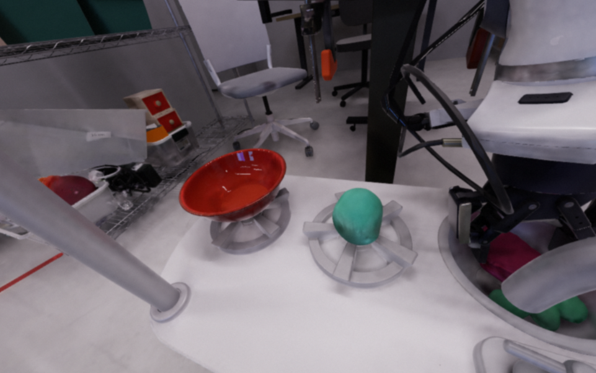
**How far back from the lens is the red bowl near 252,184?**
36 centimetres.

**The desk chair near 242,34 and the grey tap faucet near 552,268: which is further from the camera?**
The desk chair.

**Quick one: depth of the green ball near 351,222?**
21 centimetres.

**What's the distance from my viewpoint to the spot at 490,362?**
15 centimetres.

**Depth reading at the spot at 585,162?**
10 centimetres.

